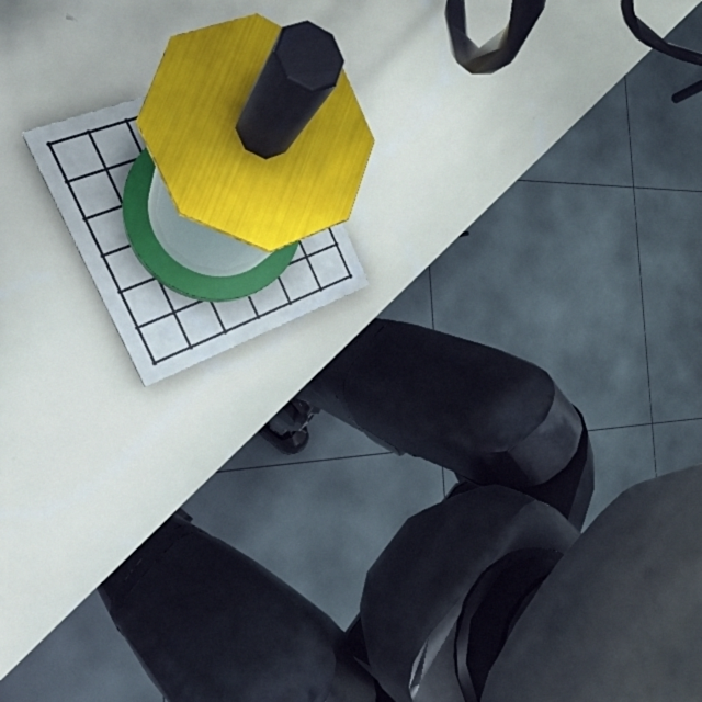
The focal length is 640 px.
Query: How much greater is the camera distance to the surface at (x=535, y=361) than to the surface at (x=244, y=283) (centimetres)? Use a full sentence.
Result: Depth-wise, the surface at (x=535, y=361) exceeds the surface at (x=244, y=283) by 96.9 centimeters.
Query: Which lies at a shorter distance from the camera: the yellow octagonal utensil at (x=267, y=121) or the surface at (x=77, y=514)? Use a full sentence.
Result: In this photo, of the yellow octagonal utensil at (x=267, y=121) and the surface at (x=77, y=514), the one closer to the camera is the yellow octagonal utensil at (x=267, y=121).
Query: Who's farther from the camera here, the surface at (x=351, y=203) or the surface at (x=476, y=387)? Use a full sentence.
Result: Measured from the camera, the farther of the surface at (x=351, y=203) and the surface at (x=476, y=387) is the surface at (x=476, y=387).
